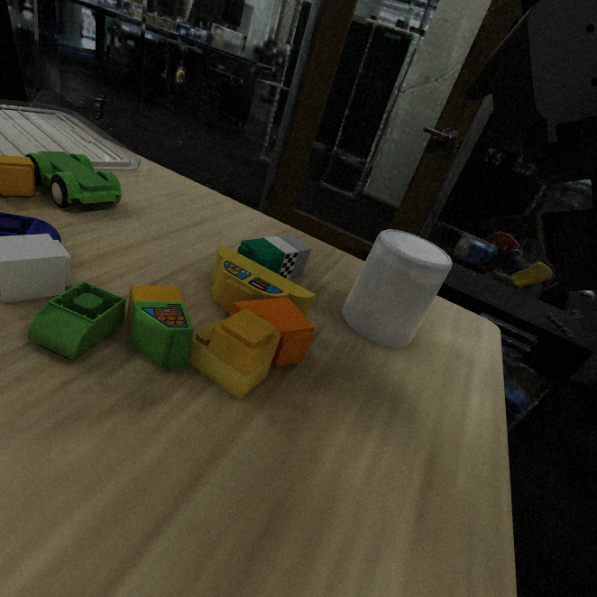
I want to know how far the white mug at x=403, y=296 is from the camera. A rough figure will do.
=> 13 inches.
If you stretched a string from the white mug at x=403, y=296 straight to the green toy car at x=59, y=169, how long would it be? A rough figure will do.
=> About 14 inches apart.
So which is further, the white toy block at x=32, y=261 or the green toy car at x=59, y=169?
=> The green toy car is further.
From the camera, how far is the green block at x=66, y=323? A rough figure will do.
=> Close to 9 inches.
